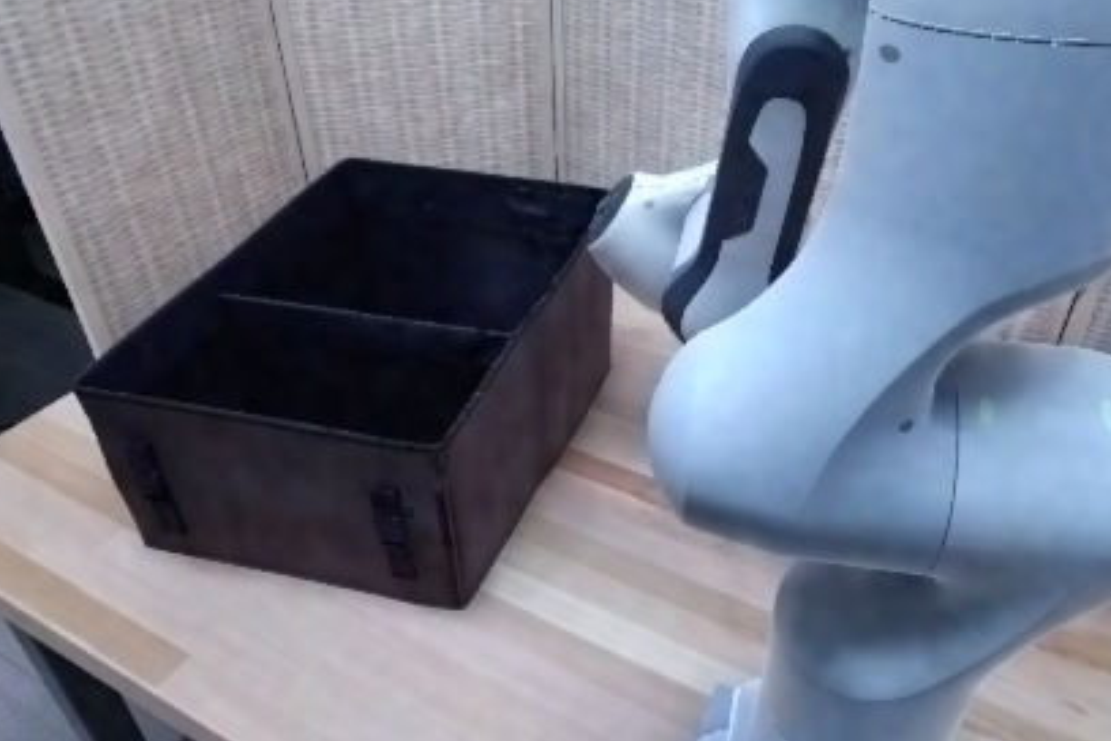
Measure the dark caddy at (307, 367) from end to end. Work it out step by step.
Physical size ≈ 45.4 cm
Edge pixels: (117, 340), (590, 408)
Apparent size = √((590 - 117)² + (408 - 340)²) = 478 px
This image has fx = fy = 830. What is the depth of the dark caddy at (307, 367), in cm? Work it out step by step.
Depth = focal length · physical size / apparent size = 830 · 45.4 / 478 = 78.8 cm
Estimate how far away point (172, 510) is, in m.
0.73
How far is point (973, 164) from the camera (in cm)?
27.5
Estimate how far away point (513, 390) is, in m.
0.74
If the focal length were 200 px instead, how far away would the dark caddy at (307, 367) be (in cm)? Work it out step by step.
Depth = focal length · physical size / apparent size = 200 · 45.4 / 478 = 19.0 cm
